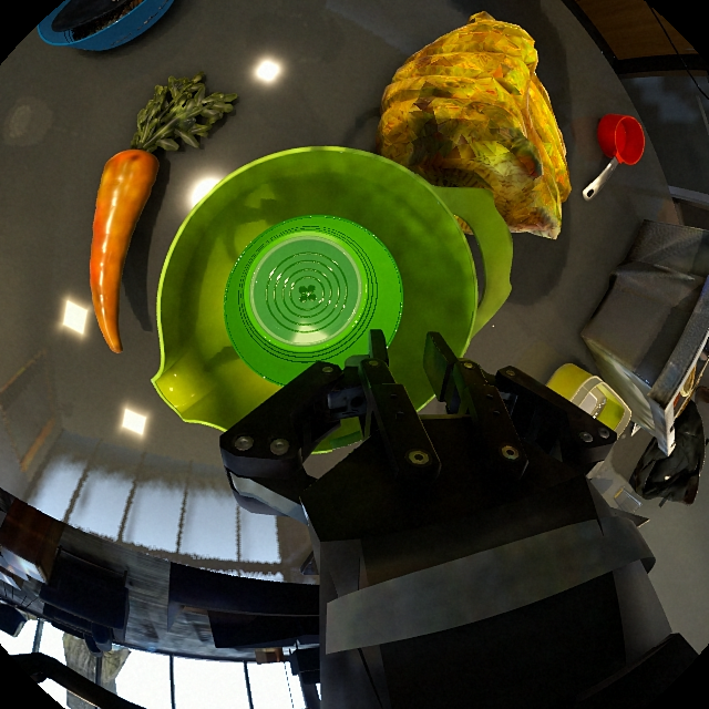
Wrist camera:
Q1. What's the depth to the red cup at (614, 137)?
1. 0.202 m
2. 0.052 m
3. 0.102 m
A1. 1

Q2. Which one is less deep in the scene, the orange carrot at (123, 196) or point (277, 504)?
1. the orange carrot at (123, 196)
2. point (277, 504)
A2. 2

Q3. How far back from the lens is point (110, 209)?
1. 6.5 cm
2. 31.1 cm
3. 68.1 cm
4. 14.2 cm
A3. 4

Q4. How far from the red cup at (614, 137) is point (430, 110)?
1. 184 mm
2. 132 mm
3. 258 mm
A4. 3

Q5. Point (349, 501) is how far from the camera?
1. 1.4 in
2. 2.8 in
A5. 2

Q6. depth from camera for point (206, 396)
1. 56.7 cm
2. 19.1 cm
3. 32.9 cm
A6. 2

